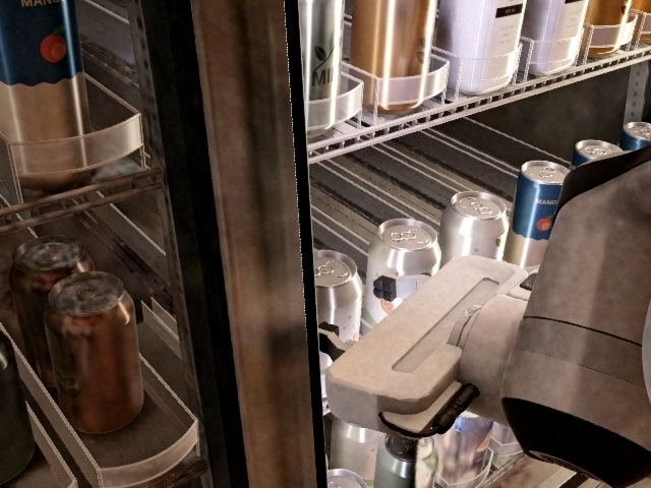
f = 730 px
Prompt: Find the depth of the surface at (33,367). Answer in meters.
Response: 0.615 m

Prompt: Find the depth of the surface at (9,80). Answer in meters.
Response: 0.397 m

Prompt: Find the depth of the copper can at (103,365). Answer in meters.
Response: 0.544 m

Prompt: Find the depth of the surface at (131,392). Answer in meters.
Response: 0.579 m

